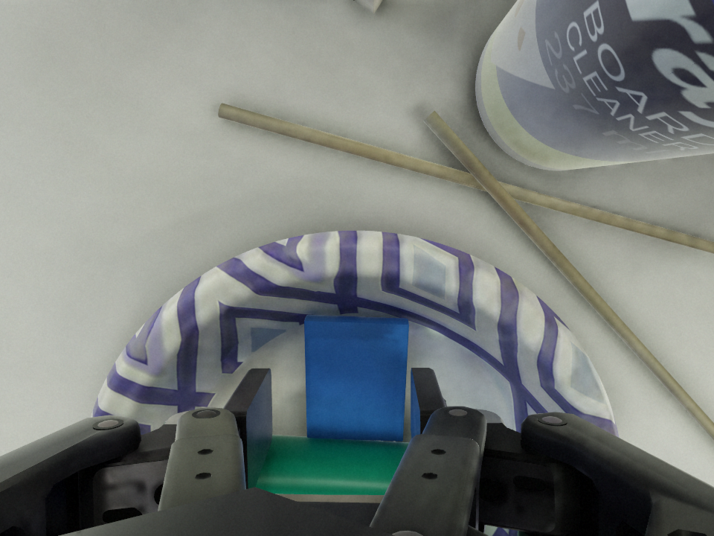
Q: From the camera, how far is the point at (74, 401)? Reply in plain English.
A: Measured from the camera, the point at (74, 401) is 21 cm away.
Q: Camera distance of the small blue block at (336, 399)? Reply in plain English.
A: The depth of the small blue block at (336, 399) is 19 cm.
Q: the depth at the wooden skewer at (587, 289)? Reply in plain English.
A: The range from the camera to the wooden skewer at (587, 289) is 19 cm.
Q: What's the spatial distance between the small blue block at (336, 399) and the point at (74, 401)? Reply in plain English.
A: The estimated distance from the point at (74, 401) to the small blue block at (336, 399) is 9 cm.
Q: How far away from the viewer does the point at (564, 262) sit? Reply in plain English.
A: From the viewpoint of this photo, the point at (564, 262) is 19 cm away.
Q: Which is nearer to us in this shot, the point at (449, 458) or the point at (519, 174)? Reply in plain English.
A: Between the point at (449, 458) and the point at (519, 174), the lens is nearest to the point at (449, 458).
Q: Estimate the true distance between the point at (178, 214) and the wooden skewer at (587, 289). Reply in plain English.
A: The actual distance between the point at (178, 214) and the wooden skewer at (587, 289) is close to 13 cm.
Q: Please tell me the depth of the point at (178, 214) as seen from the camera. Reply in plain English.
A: Seen from the camera, the point at (178, 214) lies at a depth of 20 cm.
